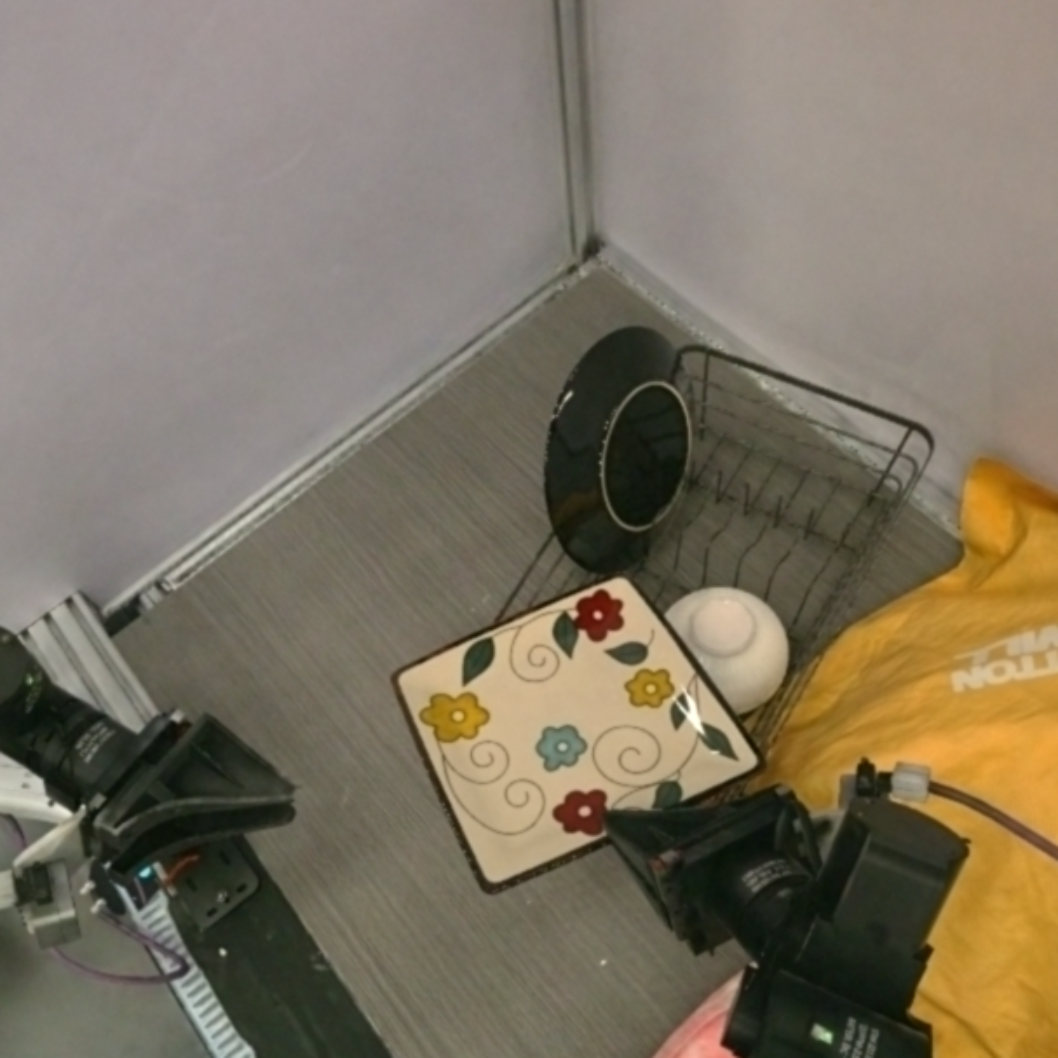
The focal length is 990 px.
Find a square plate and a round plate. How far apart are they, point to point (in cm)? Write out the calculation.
Square plate: pixel (518, 778), depth ≈ 71.4 cm
Round plate: pixel (633, 448), depth ≈ 87.9 cm
Offset across the image ≈ 29.6 cm
Depth offset = 87.9 - 71.4 = 16.5 cm
Total distance = sqrt(offset across the image^2 + depth offset^2) = sqrt(29.6^2 + 16.5^2) = 33.9 cm
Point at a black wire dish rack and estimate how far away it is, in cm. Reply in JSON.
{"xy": [692, 462], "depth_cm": 91.9}
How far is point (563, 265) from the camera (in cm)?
121.7
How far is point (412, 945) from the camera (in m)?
0.889
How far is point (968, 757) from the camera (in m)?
0.720
